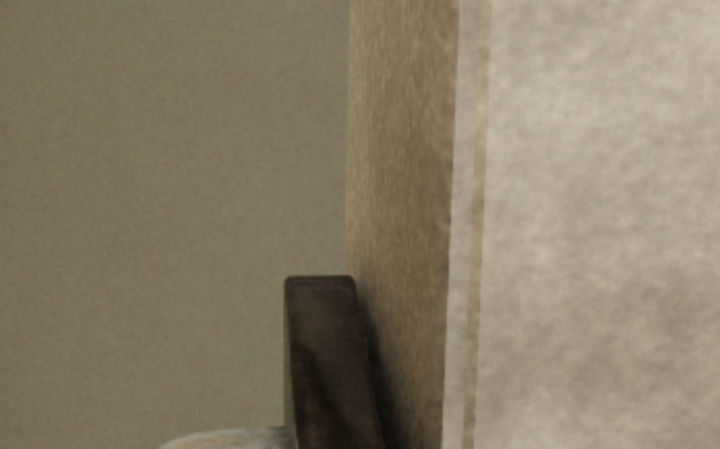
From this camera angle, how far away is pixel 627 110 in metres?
0.124

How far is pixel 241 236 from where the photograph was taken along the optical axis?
329 mm

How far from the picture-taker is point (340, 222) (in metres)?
0.330

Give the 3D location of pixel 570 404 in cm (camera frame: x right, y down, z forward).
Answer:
(1.6, 1.3, 13.3)

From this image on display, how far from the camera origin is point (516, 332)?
130mm

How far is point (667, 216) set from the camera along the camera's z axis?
12.7cm

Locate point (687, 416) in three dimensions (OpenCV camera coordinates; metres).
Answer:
(0.025, 0.014, 0.134)

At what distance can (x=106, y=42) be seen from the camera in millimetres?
314

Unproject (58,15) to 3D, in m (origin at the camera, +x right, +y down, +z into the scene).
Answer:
(-0.055, -0.038, 0.311)

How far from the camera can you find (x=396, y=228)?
5.71 inches

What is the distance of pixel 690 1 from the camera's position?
0.121m

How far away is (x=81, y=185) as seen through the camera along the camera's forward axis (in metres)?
0.323
